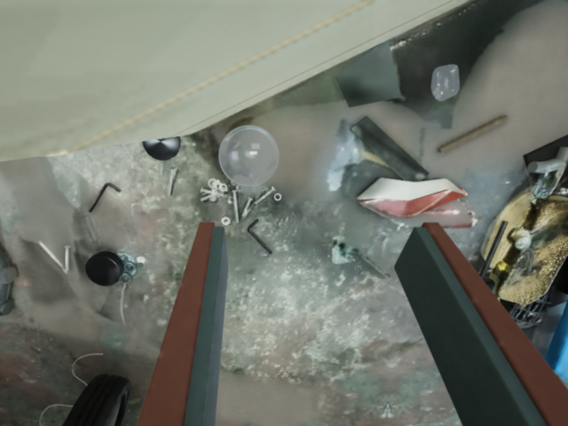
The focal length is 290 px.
Side offset from my fingertips to the dark grey flat sheet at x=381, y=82?

129 millimeters right

left or right of the gripper, the yellowish speckled slab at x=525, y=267?

right

Should the end effector go left or right so it's aligned with the clear plastic container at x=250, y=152?

left

What forward advance puts the fingertips level with the clear plastic container?

258 millimeters

Is the gripper's aim off the surface at x=202, y=94 by no more than 20 millimeters?

no

